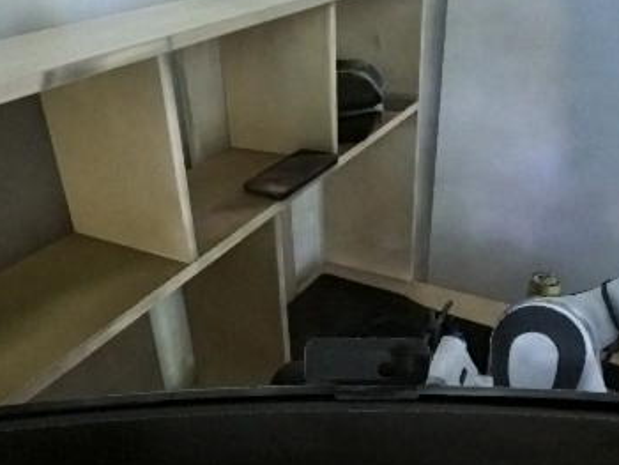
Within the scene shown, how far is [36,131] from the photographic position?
0.754 metres

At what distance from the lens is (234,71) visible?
1.064 metres

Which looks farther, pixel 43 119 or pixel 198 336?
pixel 198 336

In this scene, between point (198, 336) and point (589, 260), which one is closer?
point (198, 336)

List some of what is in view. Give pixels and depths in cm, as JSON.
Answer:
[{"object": "flat dark slab", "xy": [271, 181], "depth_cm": 92.9}, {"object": "webcam", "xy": [349, 373], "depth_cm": 42.9}]

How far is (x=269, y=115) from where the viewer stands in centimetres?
106.8

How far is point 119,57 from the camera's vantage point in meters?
0.568

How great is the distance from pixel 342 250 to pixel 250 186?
741mm

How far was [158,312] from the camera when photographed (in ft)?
3.670

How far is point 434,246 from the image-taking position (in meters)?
1.905

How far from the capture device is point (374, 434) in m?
0.459

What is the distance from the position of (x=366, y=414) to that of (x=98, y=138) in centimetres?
48.8

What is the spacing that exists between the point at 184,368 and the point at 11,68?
843 mm

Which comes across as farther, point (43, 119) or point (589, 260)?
point (589, 260)

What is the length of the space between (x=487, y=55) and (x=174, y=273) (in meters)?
1.184

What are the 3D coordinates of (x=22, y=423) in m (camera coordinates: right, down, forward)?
(-0.220, 0.145, 0.422)

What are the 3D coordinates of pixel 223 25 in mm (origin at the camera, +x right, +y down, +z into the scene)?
(-107, -247, 702)

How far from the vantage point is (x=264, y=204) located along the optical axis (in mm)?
891
